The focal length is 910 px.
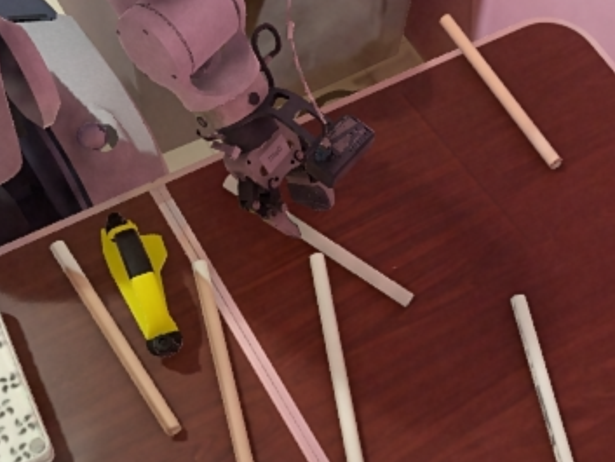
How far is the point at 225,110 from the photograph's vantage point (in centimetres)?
85.1

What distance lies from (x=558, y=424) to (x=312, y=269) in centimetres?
29.7

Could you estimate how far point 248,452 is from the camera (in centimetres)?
85.5

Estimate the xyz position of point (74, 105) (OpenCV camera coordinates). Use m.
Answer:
(-0.356, -0.189, 1.413)

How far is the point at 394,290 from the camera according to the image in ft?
3.115

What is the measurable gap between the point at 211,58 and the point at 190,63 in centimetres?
5.6

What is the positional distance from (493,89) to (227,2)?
402mm

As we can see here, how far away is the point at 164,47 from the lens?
791mm

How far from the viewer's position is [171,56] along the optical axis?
31.30 inches

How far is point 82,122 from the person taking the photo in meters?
1.385

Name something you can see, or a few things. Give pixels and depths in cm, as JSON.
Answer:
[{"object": "white pipe", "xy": [345, 257], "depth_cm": 96.6}]

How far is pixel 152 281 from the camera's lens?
88.4 cm

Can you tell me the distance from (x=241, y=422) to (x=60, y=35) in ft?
2.858

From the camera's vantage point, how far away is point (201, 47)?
2.673 ft

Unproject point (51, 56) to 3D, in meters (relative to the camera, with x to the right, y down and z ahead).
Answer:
(-0.404, -0.272, 1.468)
